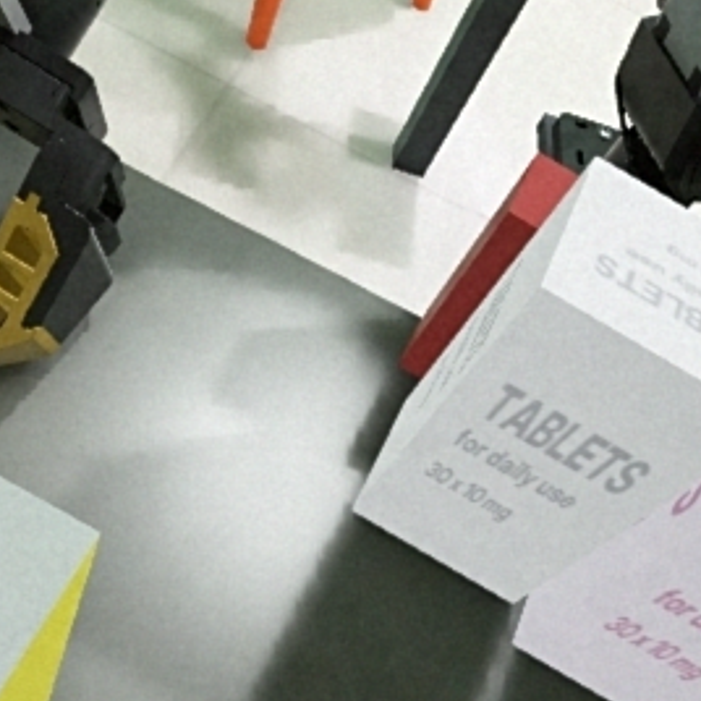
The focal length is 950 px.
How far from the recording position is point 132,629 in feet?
0.94

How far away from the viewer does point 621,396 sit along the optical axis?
254 mm

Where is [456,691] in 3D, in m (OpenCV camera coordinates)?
(0.036, 0.117, 0.314)

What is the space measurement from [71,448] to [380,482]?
0.11 m

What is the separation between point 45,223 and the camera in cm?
28.4

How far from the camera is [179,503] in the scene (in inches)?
12.48

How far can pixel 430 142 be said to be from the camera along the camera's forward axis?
1.18 meters

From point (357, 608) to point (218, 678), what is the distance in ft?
0.18

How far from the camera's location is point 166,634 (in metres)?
0.29

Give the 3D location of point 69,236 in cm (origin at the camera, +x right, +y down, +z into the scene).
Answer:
(-8.5, -3.3, 28.4)

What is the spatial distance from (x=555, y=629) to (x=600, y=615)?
0.067 feet

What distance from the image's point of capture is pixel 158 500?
315 mm

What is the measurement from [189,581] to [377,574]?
0.07 meters

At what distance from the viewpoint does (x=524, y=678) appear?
0.33 metres

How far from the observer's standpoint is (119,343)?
1.132 ft

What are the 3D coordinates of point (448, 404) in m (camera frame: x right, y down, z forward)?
(0.028, 0.017, 0.281)
